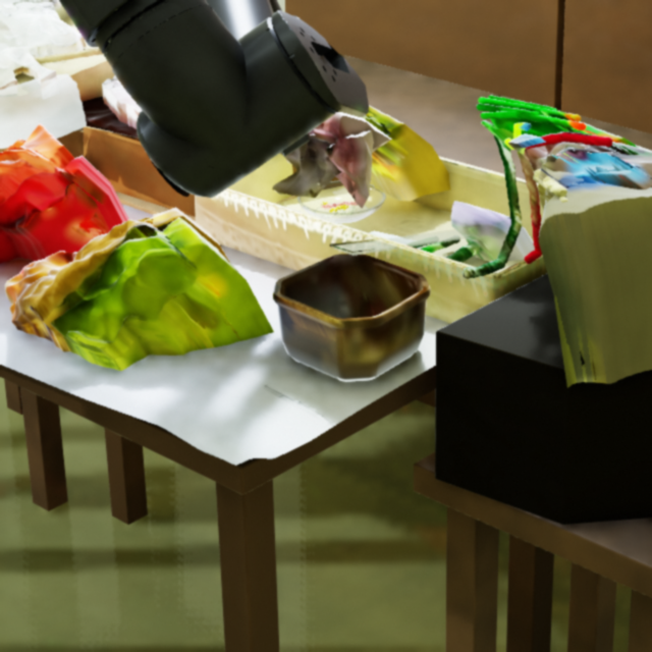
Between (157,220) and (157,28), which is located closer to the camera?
(157,28)

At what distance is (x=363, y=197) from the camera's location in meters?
1.640

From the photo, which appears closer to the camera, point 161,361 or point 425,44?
point 161,361

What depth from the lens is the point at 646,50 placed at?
7.252 feet

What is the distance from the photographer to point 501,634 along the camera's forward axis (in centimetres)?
219.5

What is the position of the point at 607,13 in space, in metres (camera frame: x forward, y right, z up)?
(2.232, 0.351, 0.389)

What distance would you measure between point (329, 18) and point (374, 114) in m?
0.739

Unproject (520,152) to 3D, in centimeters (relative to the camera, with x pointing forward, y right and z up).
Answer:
(151.3, 16.4, 14.7)

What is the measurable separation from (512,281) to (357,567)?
0.792m

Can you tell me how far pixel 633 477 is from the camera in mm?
1528

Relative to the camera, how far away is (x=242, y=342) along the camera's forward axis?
1.649 m

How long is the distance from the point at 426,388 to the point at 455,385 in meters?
0.087

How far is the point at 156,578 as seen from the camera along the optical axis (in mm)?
2322

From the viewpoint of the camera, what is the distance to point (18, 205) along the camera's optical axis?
69.26 inches

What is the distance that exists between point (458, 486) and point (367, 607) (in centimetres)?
68.9

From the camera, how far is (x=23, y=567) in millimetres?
2350

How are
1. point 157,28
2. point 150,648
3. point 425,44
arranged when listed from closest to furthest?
point 157,28
point 150,648
point 425,44

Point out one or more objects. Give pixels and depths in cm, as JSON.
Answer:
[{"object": "brown pot", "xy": [329, 323], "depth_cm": 153.9}]
